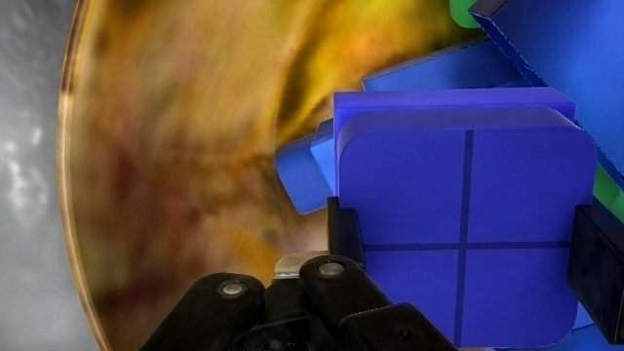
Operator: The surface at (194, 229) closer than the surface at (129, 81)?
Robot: No.
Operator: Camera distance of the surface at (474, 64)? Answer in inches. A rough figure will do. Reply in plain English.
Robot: 10 inches or so.
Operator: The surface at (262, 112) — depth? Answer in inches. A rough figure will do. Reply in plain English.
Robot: Roughly 11 inches.
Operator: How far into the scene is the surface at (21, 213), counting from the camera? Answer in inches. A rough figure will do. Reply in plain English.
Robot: About 12 inches.
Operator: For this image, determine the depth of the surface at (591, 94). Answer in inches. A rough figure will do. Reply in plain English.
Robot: Close to 9 inches.
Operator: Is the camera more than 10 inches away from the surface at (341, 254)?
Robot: No.
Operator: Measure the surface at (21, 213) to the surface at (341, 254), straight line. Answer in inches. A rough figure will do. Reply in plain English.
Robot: Roughly 9 inches.
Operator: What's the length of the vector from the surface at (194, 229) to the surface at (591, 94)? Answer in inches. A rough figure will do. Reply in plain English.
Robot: I'd say 6 inches.
